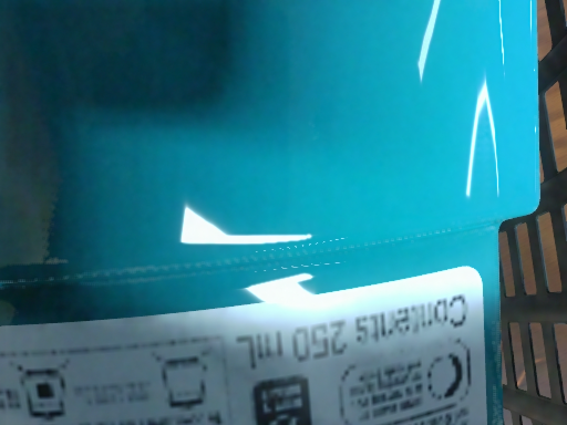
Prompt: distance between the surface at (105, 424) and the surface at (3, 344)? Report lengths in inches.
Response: 0.5

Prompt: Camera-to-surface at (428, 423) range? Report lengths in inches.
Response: 2.8

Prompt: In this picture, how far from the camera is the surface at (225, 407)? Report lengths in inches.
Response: 2.5

